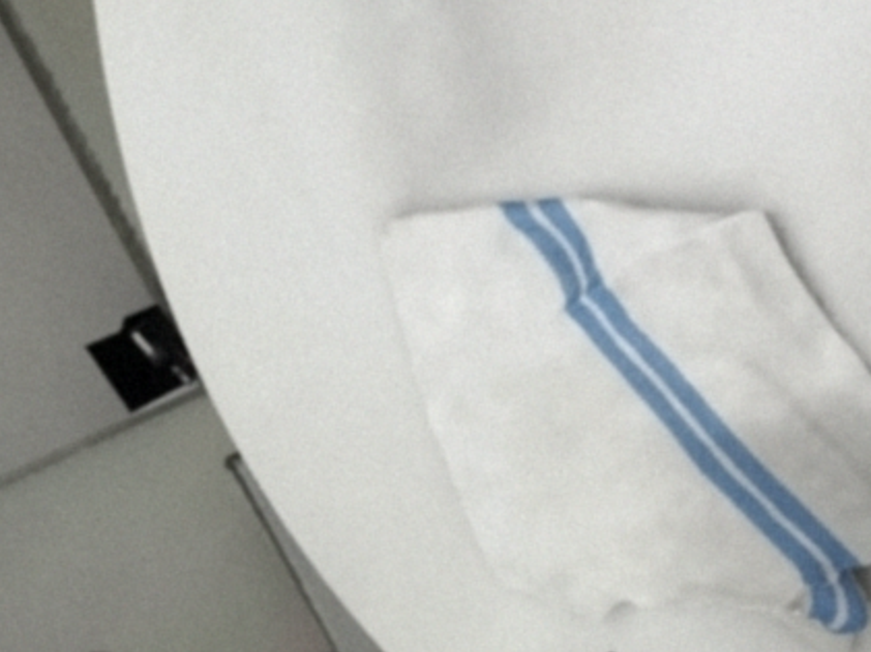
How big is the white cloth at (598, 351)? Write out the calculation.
True span ≈ 22.5 cm
Edges: (496, 203), (790, 626)
Span in pixels = √((790 - 496)² + (626 - 203)²) = 515 px
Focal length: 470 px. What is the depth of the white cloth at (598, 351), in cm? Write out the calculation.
Distance = focal length · true span / span in pixels = 470 · 22.5 / 515 = 20.5 cm
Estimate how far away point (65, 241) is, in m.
1.217
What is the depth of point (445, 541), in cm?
38.1
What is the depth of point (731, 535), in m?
0.195
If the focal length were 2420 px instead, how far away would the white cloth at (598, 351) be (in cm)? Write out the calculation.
Distance = focal length · true span / span in pixels = 2420 · 22.5 / 515 = 105.7 cm
